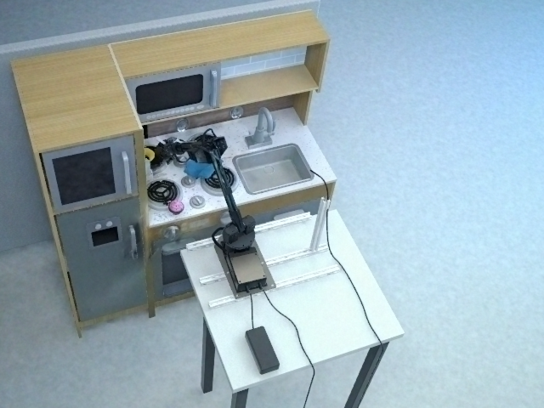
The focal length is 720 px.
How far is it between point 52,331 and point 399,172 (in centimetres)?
172.2

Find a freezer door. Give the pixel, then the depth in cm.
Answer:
(79, 182), 208.3 cm

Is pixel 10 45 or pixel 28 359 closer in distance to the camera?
pixel 10 45

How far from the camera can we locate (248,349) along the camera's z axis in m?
2.046

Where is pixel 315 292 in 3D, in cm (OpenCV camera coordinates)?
(13.3, 27.0, 218.4)

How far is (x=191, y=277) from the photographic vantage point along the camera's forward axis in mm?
2176

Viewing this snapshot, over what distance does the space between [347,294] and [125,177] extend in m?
0.751

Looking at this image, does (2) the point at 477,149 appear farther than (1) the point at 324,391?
Yes

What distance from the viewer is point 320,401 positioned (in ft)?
8.808

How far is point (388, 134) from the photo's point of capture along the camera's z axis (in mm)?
3589

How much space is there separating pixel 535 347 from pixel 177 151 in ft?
5.571

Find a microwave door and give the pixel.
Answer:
[205, 82]

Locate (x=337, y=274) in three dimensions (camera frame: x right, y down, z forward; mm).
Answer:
(202, 220, 2232)

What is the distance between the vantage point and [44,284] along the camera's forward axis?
2.882m

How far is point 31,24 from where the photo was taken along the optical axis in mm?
3854

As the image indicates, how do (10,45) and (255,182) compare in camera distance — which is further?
(255,182)

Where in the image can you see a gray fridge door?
[110,242]

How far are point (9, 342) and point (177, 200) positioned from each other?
0.924 meters

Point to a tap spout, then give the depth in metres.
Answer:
[262, 110], 2.490 metres

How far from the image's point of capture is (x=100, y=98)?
2078mm

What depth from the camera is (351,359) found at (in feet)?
9.196

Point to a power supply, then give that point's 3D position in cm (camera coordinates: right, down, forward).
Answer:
(254, 340), at (-4.9, 38.4, 202.8)
